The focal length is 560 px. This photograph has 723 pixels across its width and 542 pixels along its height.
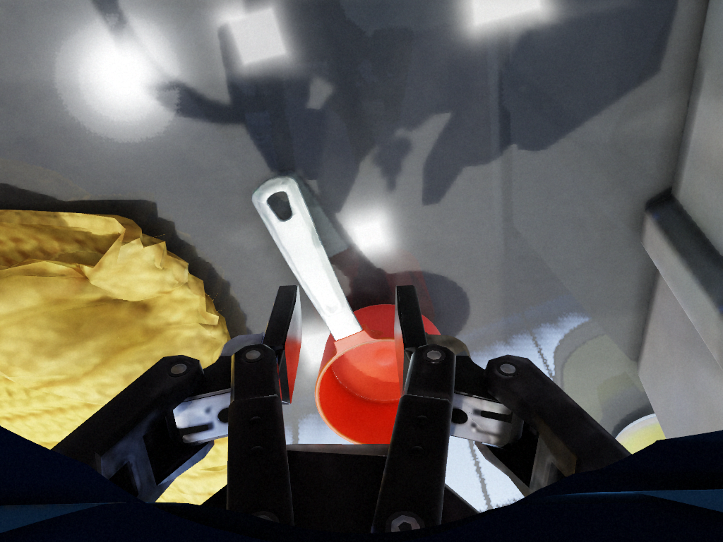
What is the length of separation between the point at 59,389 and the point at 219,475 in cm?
11.9

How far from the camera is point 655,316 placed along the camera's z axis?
0.274 m

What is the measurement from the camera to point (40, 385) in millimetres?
202

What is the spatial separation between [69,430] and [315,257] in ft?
0.518

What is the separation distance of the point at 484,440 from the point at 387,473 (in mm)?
48

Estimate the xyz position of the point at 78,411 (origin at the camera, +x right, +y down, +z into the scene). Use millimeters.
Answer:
(-134, 66, 266)

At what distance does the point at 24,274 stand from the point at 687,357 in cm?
26.8

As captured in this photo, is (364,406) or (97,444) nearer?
(97,444)

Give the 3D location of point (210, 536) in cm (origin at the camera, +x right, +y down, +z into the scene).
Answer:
(-0.4, 0.8, 1.6)

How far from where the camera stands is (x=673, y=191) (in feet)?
0.772

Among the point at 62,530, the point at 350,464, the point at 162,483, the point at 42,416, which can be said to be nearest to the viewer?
the point at 62,530

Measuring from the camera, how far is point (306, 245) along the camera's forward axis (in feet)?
0.722

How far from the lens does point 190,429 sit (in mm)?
147

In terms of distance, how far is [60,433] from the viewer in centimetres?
27.4

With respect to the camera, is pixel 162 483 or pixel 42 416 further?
pixel 42 416

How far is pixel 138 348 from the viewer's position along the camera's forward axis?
0.219 meters

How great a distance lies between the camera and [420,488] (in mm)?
105
